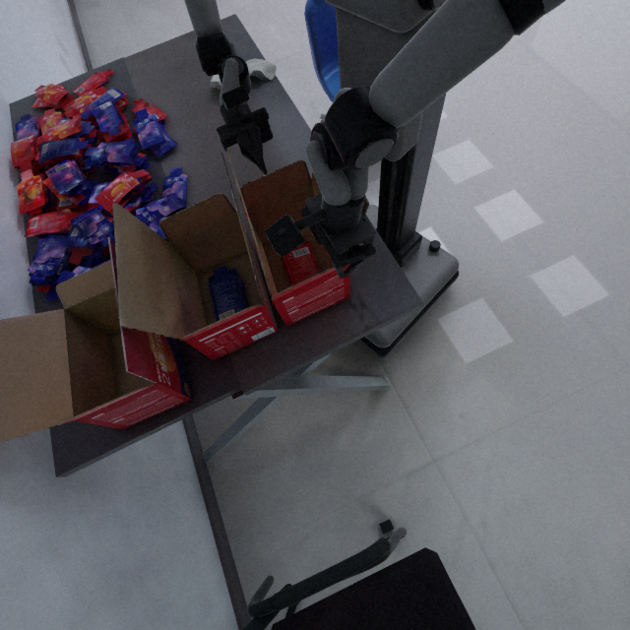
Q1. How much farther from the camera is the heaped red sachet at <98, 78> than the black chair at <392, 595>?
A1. 334 mm

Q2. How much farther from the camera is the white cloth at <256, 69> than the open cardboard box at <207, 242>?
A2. 279 mm

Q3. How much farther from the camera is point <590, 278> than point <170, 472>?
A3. 370 mm

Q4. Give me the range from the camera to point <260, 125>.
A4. 727 mm

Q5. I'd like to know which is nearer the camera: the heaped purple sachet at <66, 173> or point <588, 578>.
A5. The heaped purple sachet at <66, 173>

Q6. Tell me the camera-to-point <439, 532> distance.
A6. 1231 mm

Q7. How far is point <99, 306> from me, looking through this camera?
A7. 719 mm

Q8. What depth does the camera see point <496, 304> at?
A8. 1517 mm

